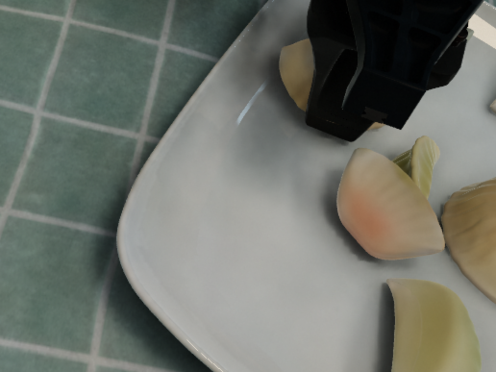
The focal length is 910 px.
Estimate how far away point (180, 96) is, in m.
0.368
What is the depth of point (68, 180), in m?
0.330
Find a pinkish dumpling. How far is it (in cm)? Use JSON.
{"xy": [378, 215], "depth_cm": 32.6}
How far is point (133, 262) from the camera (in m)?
0.286
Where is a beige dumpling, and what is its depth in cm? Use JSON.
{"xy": [472, 235], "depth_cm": 34.4}
